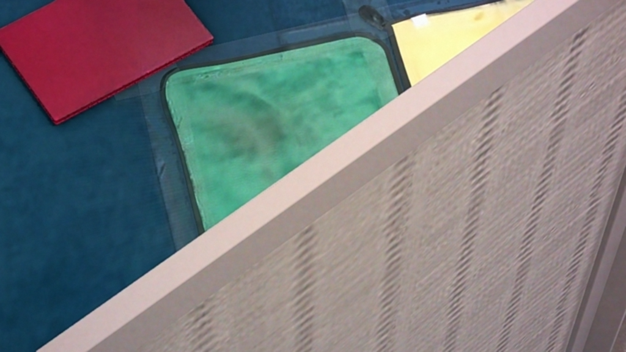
Estimate the camera's range to the red flat book located at <69, 42>. (Unit: metres)
Answer:
It's about 1.99 m away.
What is the distance between the camera and the surface at <266, 144> in metres?
Answer:
It's about 1.92 m away.
Is it more than 1.1 m from the camera to the surface at <444, 172>?
Answer:
No
Which one is more distant from the lens: the surface at <44, 311> or the surface at <300, 273>?
Answer:
The surface at <44, 311> is more distant.
